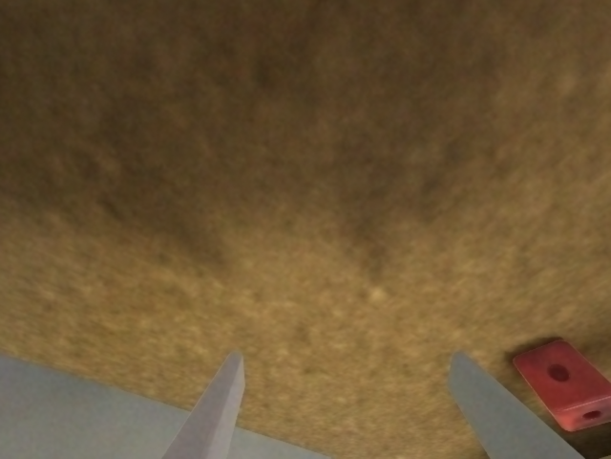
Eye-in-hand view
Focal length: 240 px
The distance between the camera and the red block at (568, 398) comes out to 13.5 cm.
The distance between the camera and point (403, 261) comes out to 12.6 cm.
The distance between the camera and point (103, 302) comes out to 14.1 cm.
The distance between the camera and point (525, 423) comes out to 6.1 cm.
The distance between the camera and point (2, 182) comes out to 10.6 cm.
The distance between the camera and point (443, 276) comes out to 13.0 cm.
